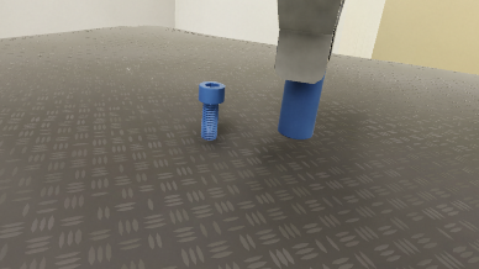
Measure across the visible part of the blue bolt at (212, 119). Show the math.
True span ≈ 2.9 cm
Edges: (212, 81), (212, 140)
Apparent span = 140 - 81 = 59 px
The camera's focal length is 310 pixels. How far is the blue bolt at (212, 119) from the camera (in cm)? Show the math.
Depth = focal length · true span / apparent span = 310 · 2.9 / 59 = 15.2 cm
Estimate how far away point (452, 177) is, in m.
0.143
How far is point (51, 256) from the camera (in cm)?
8.6
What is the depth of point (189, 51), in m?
0.376
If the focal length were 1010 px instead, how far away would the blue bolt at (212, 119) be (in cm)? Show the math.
Depth = focal length · true span / apparent span = 1010 · 2.9 / 59 = 49.6 cm
